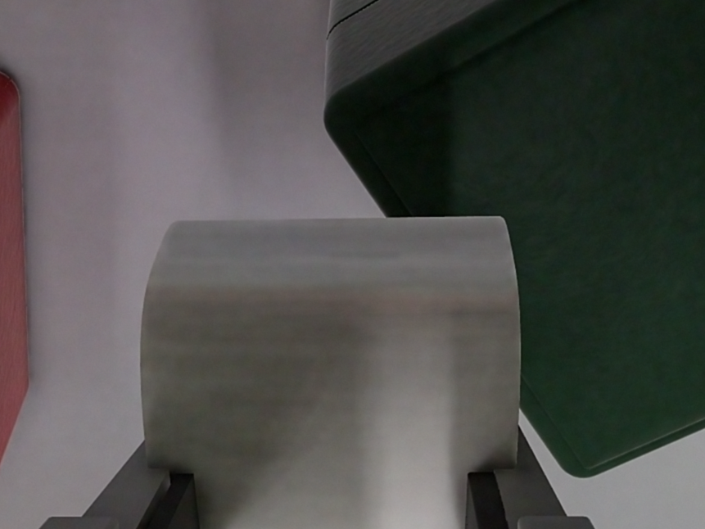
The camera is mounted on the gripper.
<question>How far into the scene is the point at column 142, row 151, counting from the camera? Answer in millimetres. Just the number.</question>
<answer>271</answer>
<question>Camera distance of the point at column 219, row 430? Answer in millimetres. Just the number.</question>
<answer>117</answer>
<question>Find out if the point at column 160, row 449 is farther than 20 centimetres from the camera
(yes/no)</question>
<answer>no</answer>
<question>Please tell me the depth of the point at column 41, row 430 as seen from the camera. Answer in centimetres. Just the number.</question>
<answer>32.3</answer>
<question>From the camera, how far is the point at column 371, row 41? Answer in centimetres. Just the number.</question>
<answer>19.1</answer>
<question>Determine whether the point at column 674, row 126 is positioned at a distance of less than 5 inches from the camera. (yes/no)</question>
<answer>no</answer>
